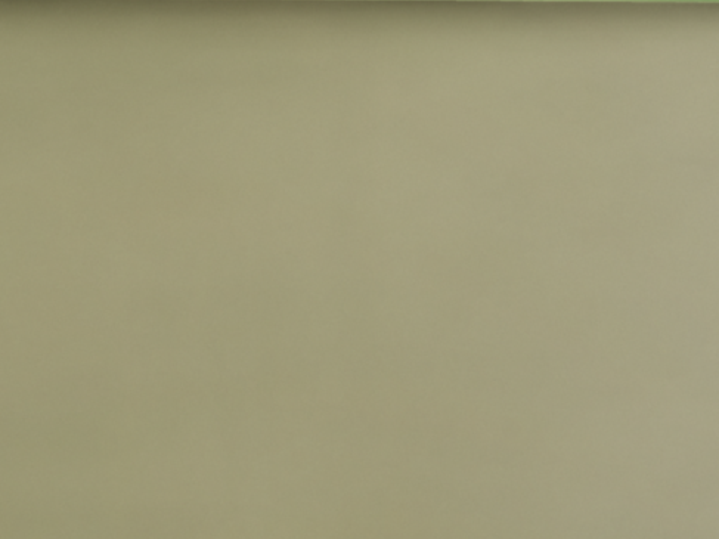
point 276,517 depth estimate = 6.2 inches
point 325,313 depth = 5.7 inches
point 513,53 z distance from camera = 5.2 inches
